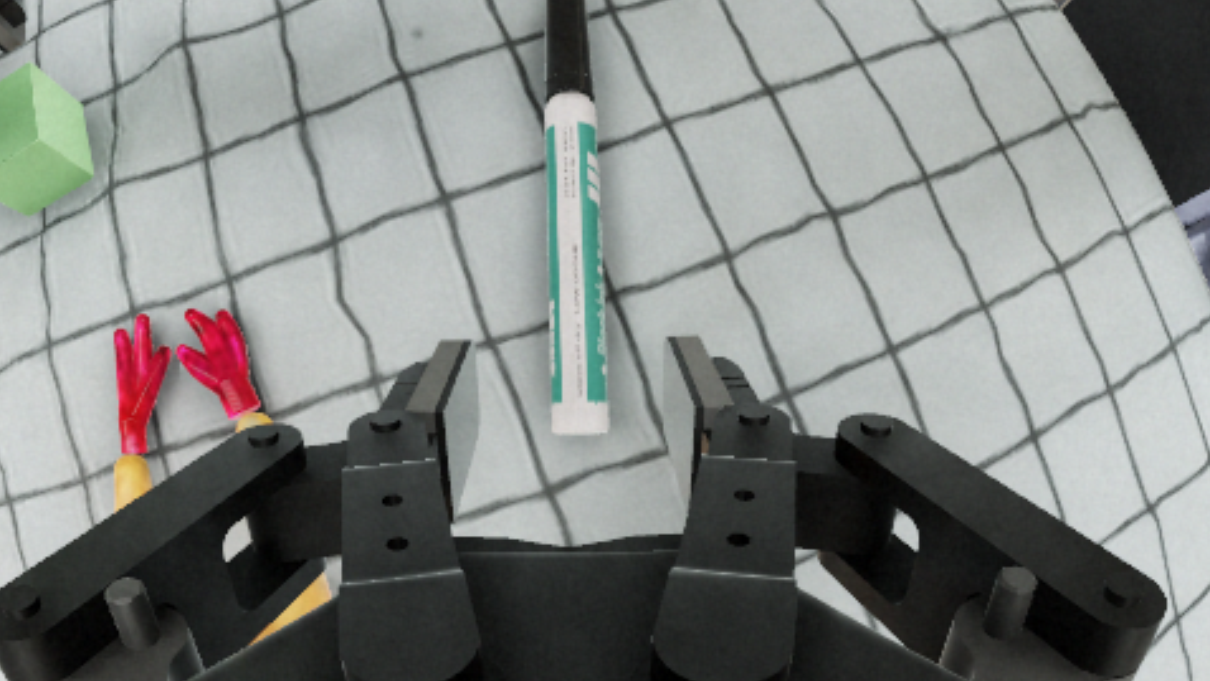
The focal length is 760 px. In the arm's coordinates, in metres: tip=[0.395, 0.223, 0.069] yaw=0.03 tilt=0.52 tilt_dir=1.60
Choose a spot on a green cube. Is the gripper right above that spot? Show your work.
Green cube: at (11, 120)
Spot straight below the gripper: (572, 409)
Gap right in the image ≈ -0.191 m
Gap up in the image ≈ 0.091 m
Image right, in the arm's axes = (cos(yaw), sin(yaw)) = (cos(0.03), sin(0.03)) = (1.000, 0.030)
Image up, in the arm's axes = (-sin(yaw), cos(yaw)) = (-0.030, 1.000)
Move = gap right × image right + gap up × image up = -0.191 × (1.000, 0.030) + 0.091 × (-0.030, 1.000) = (-0.194, 0.085) m
New position = tip + move = (0.395, 0.223) + (-0.194, 0.085) = (0.201, 0.308) m
Length of the move = √((-0.194)² + 0.085²) = 0.212 m
Lined up (within 0.02 m)? 0.212 ≥ 0.02, so no
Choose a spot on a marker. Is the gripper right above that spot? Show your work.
Marker: at (575, 231)
Spot straight below the gripper: (572, 409)
Gap right in the image ≈ 0.002 m
Gap up in the image ≈ 0.051 m
Image right, in the arm's axes = (cos(yaw), sin(yaw)) = (cos(0.03), sin(0.03)) = (1.000, 0.030)
Image up, in the arm's axes = (-sin(yaw), cos(yaw)) = (-0.030, 1.000)
Move = gap right × image right + gap up × image up = 0.002 × (1.000, 0.030) + 0.051 × (-0.030, 1.000) = (0.000, 0.051) m
New position = tip + move = (0.395, 0.223) + (0.000, 0.051) = (0.395, 0.274) m
Length of the move = √(0.000² + 0.051²) = 0.051 m
Lined up (within 0.02 m)? 0.051 ≥ 0.02, so no
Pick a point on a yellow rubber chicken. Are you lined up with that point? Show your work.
Yellow rubber chicken: at (140, 378)
Spot straight below the gripper: (572, 409)
Gap right in the image ≈ -0.137 m
Gap up in the image ≈ 0.008 m
Image right, in the arm's axes = (cos(yaw), sin(yaw)) = (cos(0.03), sin(0.03)) = (1.000, 0.030)
Image up, in the arm's axes = (-sin(yaw), cos(yaw)) = (-0.030, 1.000)
Move = gap right × image right + gap up × image up = -0.137 × (1.000, 0.030) + 0.008 × (-0.030, 1.000) = (-0.137, 0.004) m
New position = tip + move = (0.395, 0.223) + (-0.137, 0.004) = (0.258, 0.227) m
Length of the move = √((-0.137)² + 0.004²) = 0.137 m
Lined up (within 0.02 m)? 0.137 ≥ 0.02, so no
